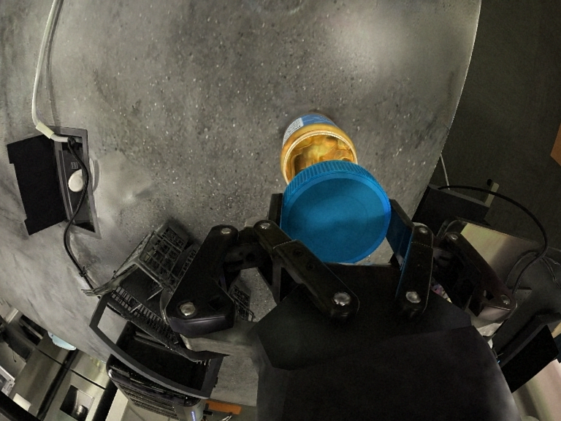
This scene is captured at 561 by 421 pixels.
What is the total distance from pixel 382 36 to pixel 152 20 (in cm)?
30.7

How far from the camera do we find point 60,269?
0.49 metres

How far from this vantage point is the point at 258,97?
297 mm

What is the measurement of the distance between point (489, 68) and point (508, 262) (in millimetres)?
1314

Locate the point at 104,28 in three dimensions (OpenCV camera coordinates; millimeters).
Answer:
(-262, -271, 237)

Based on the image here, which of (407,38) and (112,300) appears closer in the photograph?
(407,38)

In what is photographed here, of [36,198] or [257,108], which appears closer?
[257,108]

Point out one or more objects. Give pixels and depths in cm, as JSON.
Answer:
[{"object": "white plug", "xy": [77, 186], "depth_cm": 37.0}, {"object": "dark grey utensil basket", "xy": [146, 291], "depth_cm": 34.3}, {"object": "table fork", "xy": [113, 282], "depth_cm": 28.7}, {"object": "white cable", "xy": [44, 129], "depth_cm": 28.6}]

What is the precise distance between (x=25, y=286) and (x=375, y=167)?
1.22 metres

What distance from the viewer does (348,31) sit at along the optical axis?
249mm

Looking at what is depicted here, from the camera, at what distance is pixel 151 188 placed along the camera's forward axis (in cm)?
36.4

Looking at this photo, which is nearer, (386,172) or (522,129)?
(386,172)

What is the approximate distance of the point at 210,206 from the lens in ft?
1.23

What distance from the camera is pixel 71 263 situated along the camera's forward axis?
18.48 inches

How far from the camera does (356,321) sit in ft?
0.24

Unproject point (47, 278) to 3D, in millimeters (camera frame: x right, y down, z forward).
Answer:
(-728, 214, 522)

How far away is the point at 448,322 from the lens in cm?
6.9

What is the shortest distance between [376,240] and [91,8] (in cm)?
49.1
